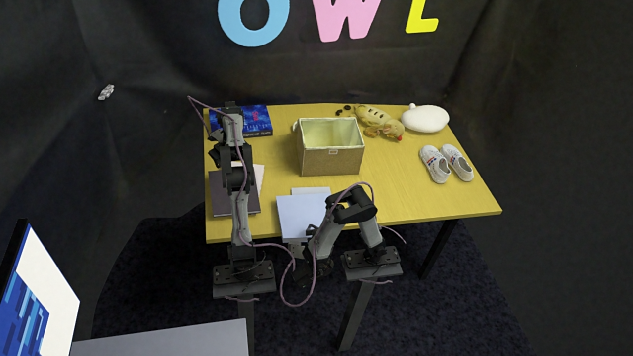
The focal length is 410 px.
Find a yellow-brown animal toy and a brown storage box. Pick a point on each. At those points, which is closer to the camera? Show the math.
Yellow-brown animal toy: at (368, 117), depth ≈ 202.6 cm
Brown storage box: at (332, 156), depth ≈ 172.1 cm
Compare the depths: 172.1 < 202.6
Closer to the camera: brown storage box
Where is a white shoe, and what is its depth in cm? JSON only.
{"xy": [436, 169], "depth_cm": 182.8}
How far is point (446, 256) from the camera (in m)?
2.471
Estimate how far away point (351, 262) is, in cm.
146.8
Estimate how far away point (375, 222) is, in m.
1.269
